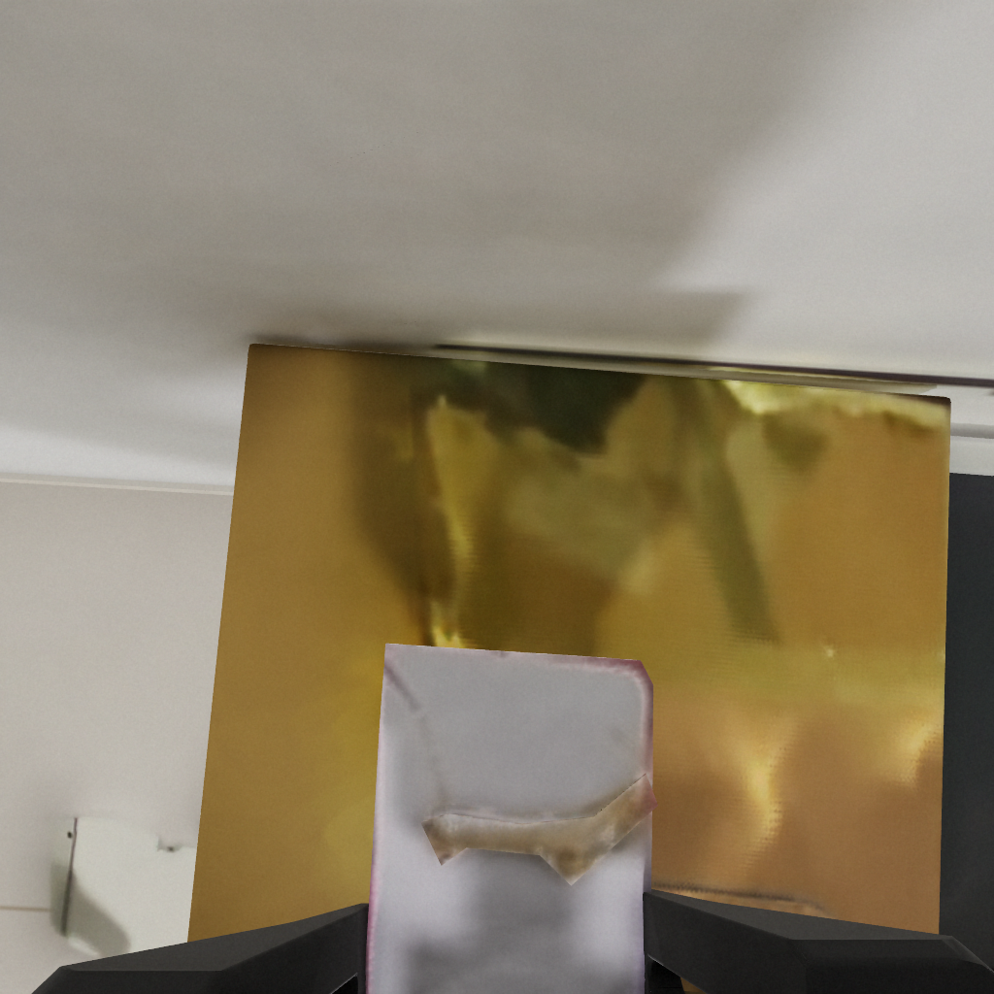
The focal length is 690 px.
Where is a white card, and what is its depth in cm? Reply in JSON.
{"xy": [469, 757], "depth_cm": 12.9}
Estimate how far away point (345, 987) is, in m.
0.121
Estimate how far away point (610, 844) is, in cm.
12.4
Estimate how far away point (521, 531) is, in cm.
21.6
